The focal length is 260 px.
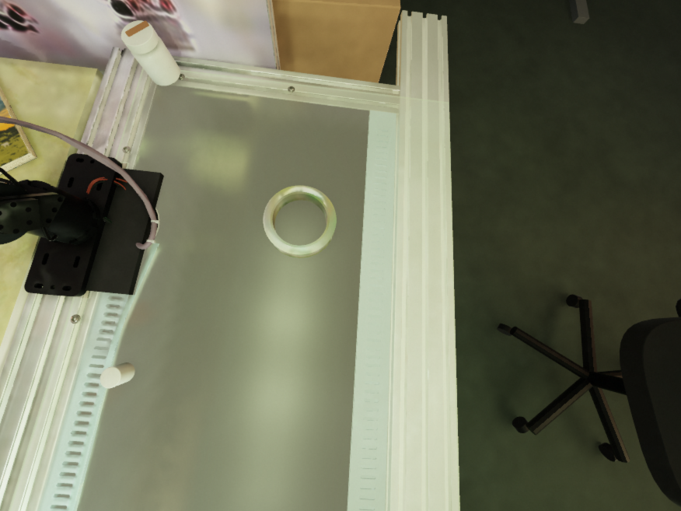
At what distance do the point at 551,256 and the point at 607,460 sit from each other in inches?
33.36

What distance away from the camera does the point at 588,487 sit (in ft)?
3.701

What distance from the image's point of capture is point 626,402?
121.3cm

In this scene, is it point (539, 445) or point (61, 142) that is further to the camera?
point (539, 445)

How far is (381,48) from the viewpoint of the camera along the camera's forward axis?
59.8 centimetres

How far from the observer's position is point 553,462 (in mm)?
1130

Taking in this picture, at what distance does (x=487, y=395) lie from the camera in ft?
3.776

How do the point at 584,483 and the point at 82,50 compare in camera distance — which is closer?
the point at 82,50

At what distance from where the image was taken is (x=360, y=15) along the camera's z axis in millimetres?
526

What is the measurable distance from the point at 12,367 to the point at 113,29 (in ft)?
1.701

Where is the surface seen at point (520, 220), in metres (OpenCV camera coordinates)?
(0.873, -0.179, 1.331)

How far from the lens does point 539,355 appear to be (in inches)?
47.63

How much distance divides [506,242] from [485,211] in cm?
17.3

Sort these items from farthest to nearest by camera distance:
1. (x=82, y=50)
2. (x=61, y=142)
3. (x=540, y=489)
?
(x=540, y=489), (x=82, y=50), (x=61, y=142)

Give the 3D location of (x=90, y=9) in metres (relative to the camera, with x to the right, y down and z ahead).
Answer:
(-0.381, -0.375, 0.367)

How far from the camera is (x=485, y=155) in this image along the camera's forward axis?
1383 millimetres

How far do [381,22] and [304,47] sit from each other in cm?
17.5
